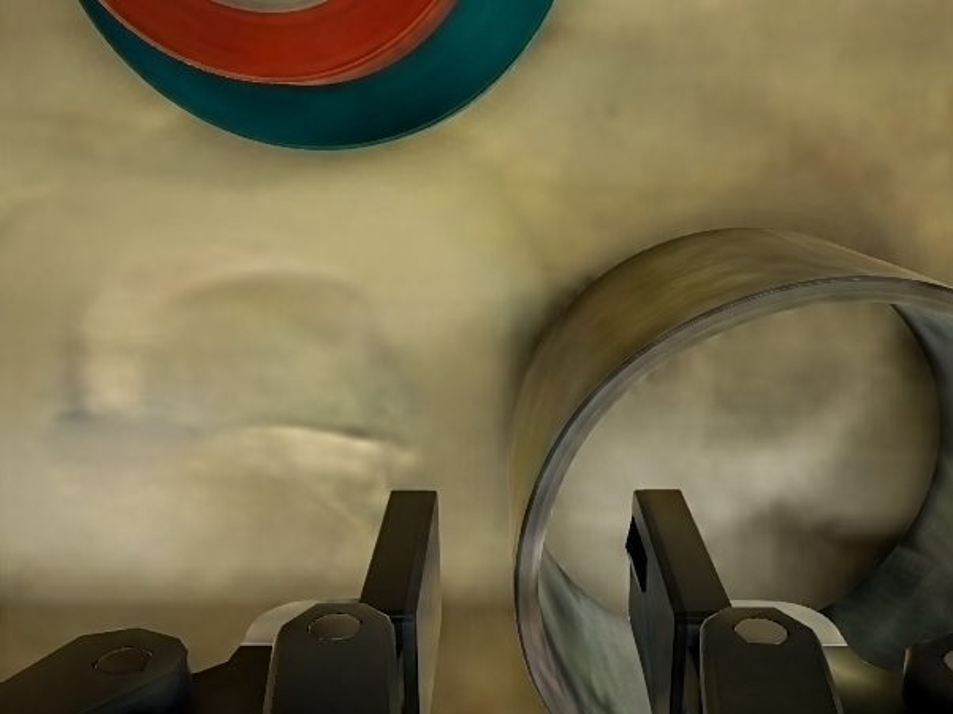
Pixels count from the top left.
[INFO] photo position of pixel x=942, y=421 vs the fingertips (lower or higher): Higher.
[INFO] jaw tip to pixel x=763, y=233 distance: 2.5in.
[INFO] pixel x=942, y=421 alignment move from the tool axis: Right by 2.9in, up by 0.4in.
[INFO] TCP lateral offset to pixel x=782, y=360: Right by 1.8in.
